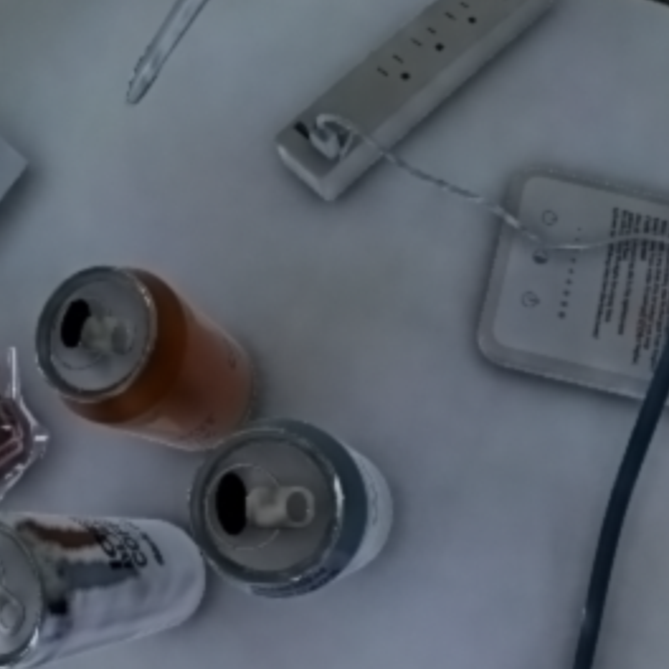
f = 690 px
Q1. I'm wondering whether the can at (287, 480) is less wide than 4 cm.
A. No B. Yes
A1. A

